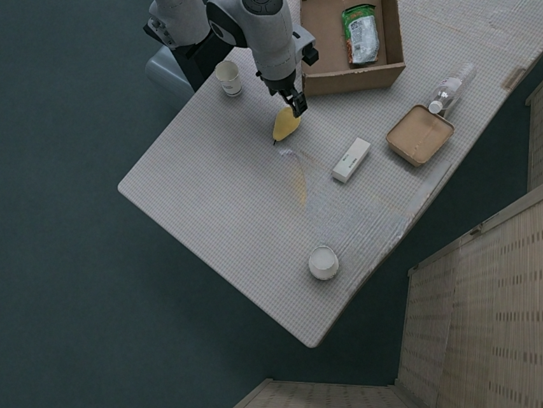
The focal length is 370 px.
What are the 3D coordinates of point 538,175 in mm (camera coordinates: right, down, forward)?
(1032, -110, 1482)

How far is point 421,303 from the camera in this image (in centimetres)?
126.0

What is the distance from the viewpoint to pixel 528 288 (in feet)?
1.896

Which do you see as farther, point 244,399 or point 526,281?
point 244,399

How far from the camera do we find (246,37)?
69.3 cm

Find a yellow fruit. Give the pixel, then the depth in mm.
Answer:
(281, 127), 1002 mm

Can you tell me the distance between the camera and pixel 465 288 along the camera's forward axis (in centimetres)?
85.9

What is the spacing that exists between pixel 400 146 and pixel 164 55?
3.917ft

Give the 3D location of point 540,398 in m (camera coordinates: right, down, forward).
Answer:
(0.354, 0.256, 0.506)

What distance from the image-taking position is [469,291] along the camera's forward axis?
0.828 m

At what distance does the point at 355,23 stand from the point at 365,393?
1182 mm

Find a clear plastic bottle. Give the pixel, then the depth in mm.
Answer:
(443, 90), 894 mm

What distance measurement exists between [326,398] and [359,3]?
3.991ft

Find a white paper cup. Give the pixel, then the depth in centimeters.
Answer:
(230, 72), 108.4 centimeters

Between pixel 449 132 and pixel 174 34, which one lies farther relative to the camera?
pixel 174 34

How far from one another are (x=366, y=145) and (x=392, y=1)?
0.413m

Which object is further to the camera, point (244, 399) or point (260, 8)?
point (244, 399)

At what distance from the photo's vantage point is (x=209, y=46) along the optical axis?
1.203 m

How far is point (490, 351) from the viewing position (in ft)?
2.221

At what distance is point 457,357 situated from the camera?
2.743ft
